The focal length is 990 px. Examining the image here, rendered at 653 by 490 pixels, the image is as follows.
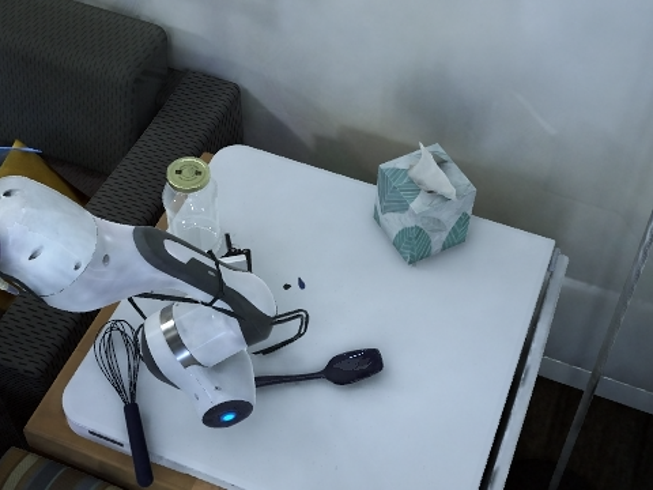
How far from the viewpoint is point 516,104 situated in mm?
1740

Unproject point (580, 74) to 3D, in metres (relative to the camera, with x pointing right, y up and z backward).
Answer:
(0.415, 0.280, -1.644)

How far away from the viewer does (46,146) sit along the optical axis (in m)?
1.997

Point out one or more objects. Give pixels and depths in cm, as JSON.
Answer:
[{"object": "dark spoon", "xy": [362, 360], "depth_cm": 148.3}, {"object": "gold jar lid", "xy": [189, 177], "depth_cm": 148.5}, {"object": "tissue box", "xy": [429, 178], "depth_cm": 152.6}, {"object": "dark whisk", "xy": [139, 459], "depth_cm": 136.1}]

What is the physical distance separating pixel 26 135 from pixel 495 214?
0.955 metres

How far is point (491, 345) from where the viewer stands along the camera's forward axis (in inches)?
59.99

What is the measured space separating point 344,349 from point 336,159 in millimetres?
609

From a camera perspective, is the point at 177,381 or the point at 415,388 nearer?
the point at 177,381

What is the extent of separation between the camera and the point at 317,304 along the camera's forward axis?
1.560 meters

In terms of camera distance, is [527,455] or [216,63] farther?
[527,455]

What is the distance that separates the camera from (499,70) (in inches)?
66.89

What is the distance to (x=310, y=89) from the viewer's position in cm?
190.1

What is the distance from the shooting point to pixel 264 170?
1735mm

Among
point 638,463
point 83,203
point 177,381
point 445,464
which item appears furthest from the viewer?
point 638,463

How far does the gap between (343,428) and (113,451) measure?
1.097 feet

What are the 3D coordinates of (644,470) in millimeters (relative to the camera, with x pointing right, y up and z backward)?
(680, -482, -2154)

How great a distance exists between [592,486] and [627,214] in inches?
25.15

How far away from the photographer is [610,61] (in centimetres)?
160.5
